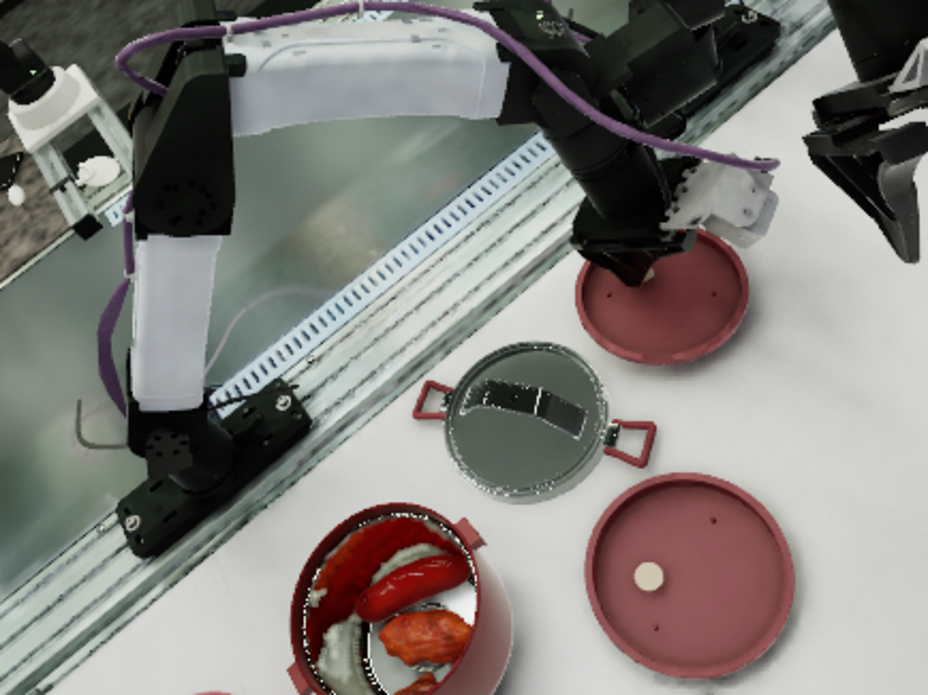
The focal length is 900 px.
Query: Does the red round lid at [659, 550] measure wider than 0.2 metres across?
A) No B) Yes
Result: A)
Query: How far apart, point to point, are the red sausage at [430, 574] and the red round lid at [659, 550]?
A) 0.58 metres B) 0.17 metres C) 0.32 metres D) 1.05 metres
Result: B)
